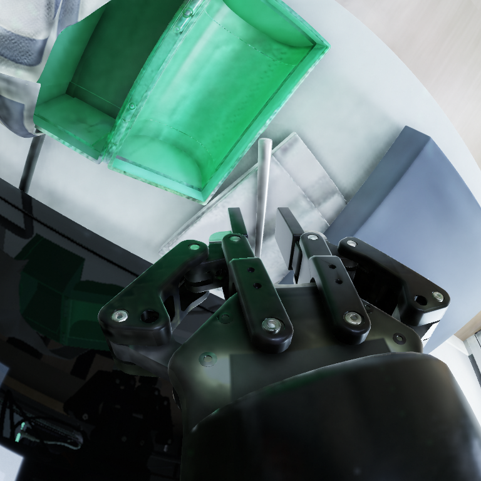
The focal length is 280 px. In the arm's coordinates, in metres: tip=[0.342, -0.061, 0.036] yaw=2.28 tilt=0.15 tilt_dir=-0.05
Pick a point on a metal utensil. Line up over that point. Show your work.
Metal utensil: pixel (260, 203)
Where the gripper would land: (256, 187)
Offset right in the picture ~ 0.004 m
Offset up in the picture ~ -0.010 m
Picture right, in the arm's axes = (cos(yaw), sin(yaw)) = (cos(2.28), sin(2.28)) = (-0.651, 0.759)
Picture up, in the arm's axes = (-sin(yaw), cos(yaw)) = (-0.759, -0.651)
Move = offset right * picture right + offset up * picture up = 0.004 * (-0.651, 0.759) + (-0.010) * (-0.759, -0.651) = (0.005, 0.010) m
Goal = tip + move = (0.342, -0.061) + (0.005, 0.010) = (0.347, -0.051) m
Length of the move = sqrt(0.005**2 + 0.010**2) = 0.011 m
Lined up already (within 0.02 m)? 0.011 < 0.02, so yes
